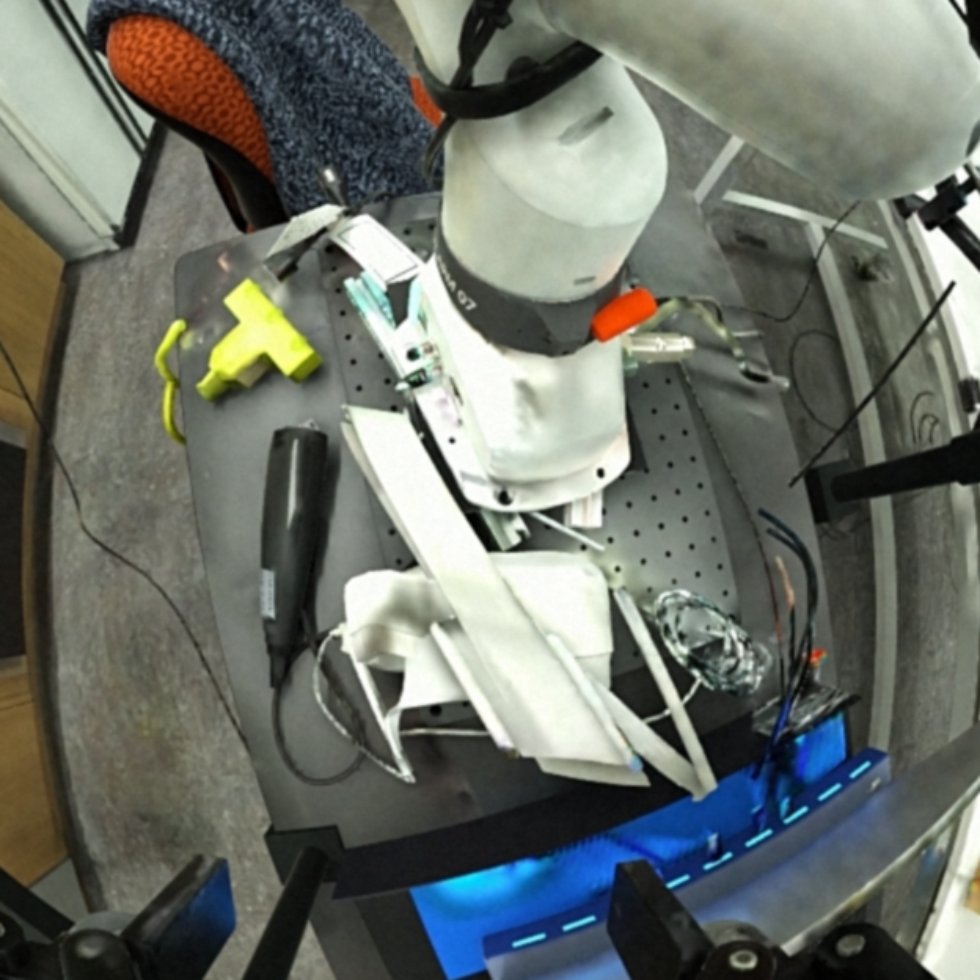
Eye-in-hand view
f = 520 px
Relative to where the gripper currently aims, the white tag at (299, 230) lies 4.3 inches to the left and 14.1 inches up.
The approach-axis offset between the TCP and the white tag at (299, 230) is 9.2 inches.
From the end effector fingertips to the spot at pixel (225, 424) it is 16.7 inches.
